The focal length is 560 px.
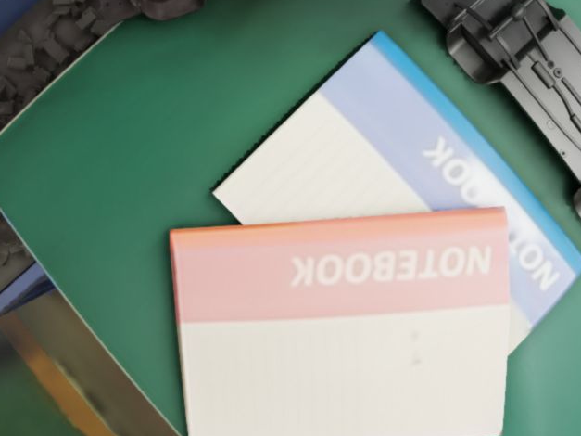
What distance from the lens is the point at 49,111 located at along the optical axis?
0.329 metres

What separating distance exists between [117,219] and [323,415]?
0.563ft

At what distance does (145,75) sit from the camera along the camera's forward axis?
0.329m

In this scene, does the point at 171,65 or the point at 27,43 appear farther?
the point at 27,43

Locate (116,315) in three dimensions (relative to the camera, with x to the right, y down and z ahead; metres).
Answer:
(-0.107, 0.061, 0.333)

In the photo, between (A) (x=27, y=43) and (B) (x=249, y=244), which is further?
(A) (x=27, y=43)

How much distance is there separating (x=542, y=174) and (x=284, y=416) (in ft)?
0.714

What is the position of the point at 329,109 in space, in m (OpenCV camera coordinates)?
(0.023, -0.062, 0.319)

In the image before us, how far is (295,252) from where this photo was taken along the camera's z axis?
31.5cm

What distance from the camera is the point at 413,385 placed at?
12.43 inches

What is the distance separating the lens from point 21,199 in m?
0.330

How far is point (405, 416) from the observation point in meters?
0.319

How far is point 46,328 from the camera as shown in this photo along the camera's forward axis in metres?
1.076

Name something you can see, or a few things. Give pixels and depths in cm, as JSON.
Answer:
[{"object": "notebook", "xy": [428, 335], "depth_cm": 31.3}]

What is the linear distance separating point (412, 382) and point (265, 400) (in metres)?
0.087

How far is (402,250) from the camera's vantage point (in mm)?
312

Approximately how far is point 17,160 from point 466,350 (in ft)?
0.987
